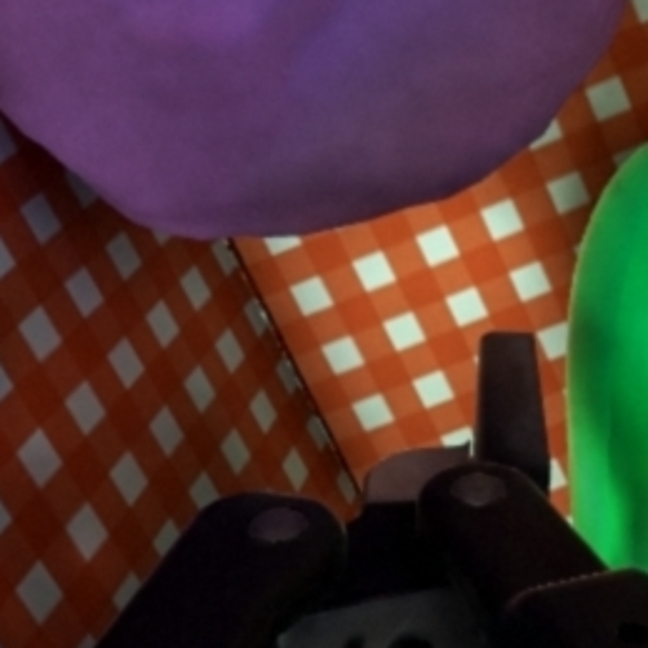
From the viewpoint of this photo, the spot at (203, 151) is 0.14 m away.
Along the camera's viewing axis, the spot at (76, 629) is 0.15 m out.
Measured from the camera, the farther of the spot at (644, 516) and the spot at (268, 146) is the spot at (644, 516).
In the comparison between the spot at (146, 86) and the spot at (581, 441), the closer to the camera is the spot at (146, 86).
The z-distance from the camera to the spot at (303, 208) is 0.14 m.
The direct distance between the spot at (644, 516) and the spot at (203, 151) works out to 0.08 m.
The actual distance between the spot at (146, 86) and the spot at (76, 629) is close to 0.06 m.
